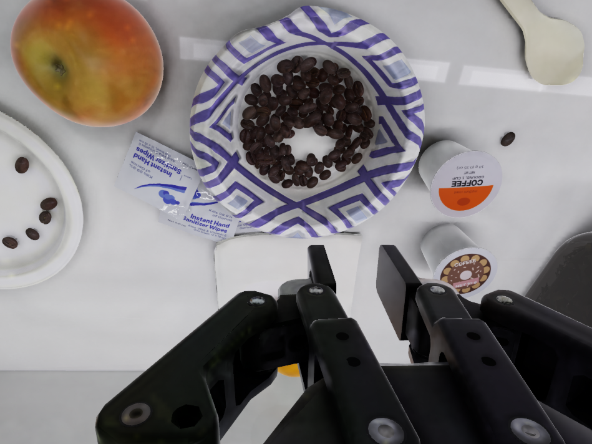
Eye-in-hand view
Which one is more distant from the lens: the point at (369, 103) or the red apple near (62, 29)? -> The point at (369, 103) is deeper.
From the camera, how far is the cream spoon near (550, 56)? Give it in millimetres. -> Close to 280 millimetres.
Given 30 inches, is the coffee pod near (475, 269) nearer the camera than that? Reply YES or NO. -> YES
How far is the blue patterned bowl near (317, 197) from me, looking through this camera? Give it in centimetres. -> I'd estimate 31 centimetres.
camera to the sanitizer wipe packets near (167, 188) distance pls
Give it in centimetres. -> It's 30 centimetres away.
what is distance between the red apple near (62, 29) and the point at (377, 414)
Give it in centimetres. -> Roughly 21 centimetres.
